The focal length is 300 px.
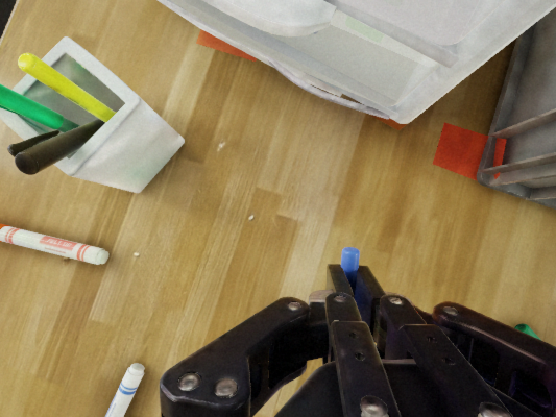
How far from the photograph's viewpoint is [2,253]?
28.4cm

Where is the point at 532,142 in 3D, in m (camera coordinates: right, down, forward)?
(0.212, -0.055, 0.243)

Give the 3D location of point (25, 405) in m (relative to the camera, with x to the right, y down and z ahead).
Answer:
(-0.226, 0.176, 0.275)

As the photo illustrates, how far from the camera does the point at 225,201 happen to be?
28.8 cm

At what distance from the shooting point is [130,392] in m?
0.263

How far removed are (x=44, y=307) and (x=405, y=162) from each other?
0.366 m

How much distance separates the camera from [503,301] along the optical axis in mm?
281

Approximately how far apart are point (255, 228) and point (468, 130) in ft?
0.764

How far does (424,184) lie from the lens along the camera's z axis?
289 millimetres

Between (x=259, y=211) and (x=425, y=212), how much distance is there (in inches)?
6.34

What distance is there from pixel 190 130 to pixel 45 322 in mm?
221

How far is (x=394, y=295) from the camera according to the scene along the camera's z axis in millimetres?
122

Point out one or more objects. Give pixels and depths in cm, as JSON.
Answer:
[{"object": "white marker", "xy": [69, 251], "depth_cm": 26.9}, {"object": "yellow pen", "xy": [52, 80], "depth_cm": 15.7}]

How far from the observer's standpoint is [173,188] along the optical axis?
0.946ft

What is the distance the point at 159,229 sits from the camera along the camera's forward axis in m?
0.286

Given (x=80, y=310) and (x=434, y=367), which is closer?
(x=434, y=367)

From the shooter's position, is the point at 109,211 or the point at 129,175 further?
the point at 109,211
